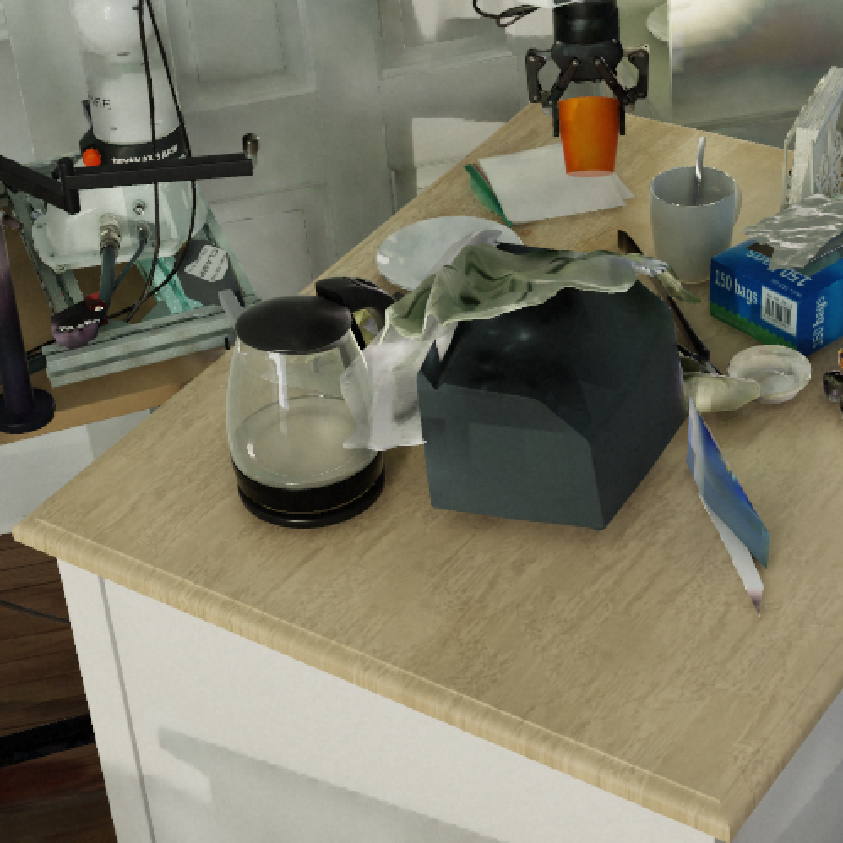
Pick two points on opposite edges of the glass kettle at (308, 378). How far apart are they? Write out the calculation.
Actual size ≈ 23.2 cm
Edge pixels: (298, 513), (317, 280)
Size in pixels = √((317 - 298)² + (513 - 280)²) = 234 px
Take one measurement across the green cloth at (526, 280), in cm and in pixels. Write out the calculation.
Actual size ≈ 25.9 cm
Edge pixels: (402, 297), (665, 263)
Size in pixels = √((665 - 402)² + (297 - 263)²) = 265 px
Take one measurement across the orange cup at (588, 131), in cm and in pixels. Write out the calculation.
Actual size ≈ 9.5 cm
Edge pixels: (588, 96), (588, 176)
Size in pixels = 176 - 96 = 80 px
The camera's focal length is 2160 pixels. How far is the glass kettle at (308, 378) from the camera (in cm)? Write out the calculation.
Depth = focal length · actual size / size in pixels = 2160 · 23.2 / 234 = 214.2 cm
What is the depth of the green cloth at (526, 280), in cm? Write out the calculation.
Depth = focal length · actual size / size in pixels = 2160 · 25.9 / 265 = 211.1 cm
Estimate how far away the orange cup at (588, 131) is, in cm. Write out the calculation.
Depth = focal length · actual size / size in pixels = 2160 · 9.5 / 80 = 256.5 cm
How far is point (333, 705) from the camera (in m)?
2.097
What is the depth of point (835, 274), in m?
2.274
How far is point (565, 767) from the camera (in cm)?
186.6
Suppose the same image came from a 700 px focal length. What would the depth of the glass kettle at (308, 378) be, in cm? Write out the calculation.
Depth = focal length · actual size / size in pixels = 700 · 23.2 / 234 = 69.4 cm
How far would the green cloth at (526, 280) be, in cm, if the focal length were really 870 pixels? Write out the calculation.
Depth = focal length · actual size / size in pixels = 870 · 25.9 / 265 = 85.0 cm
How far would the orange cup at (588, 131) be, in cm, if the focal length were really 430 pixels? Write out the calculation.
Depth = focal length · actual size / size in pixels = 430 · 9.5 / 80 = 51.1 cm
